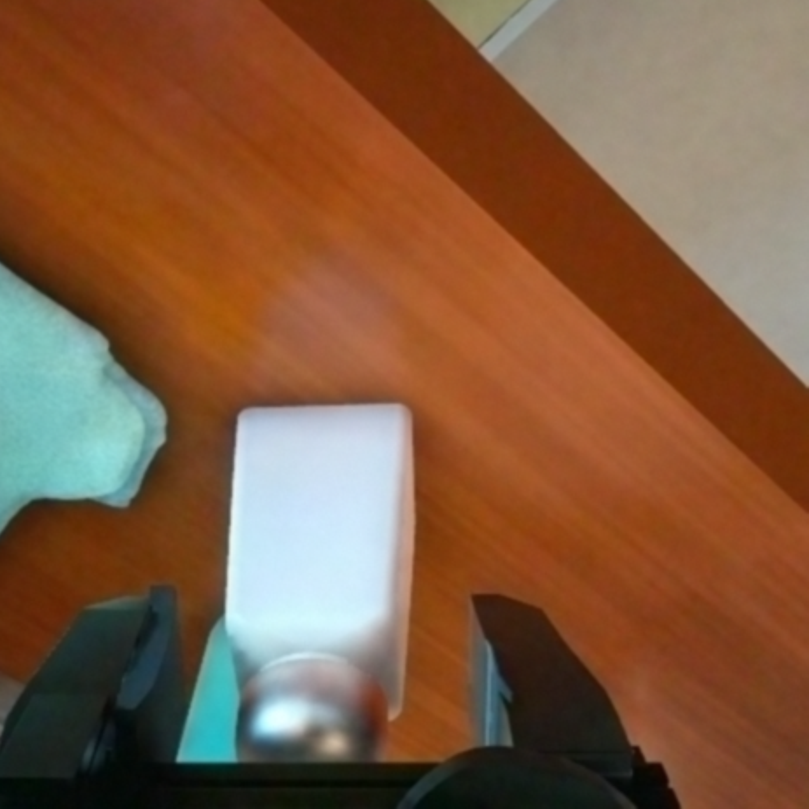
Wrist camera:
What distance is the white container at column 311, row 463 from the robot's fingertips? Answer: 3.6 cm
Is the pointing axis of your fingers within 4.7 cm of the spot at pixel column 712, row 633? Answer: No
Can you tell me how I should move the hand, sideways, vertically and forward or back, to get to the spot at pixel column 528, row 254? Answer: Right: 3.7 cm, up: 6.6 cm, forward: 2.8 cm
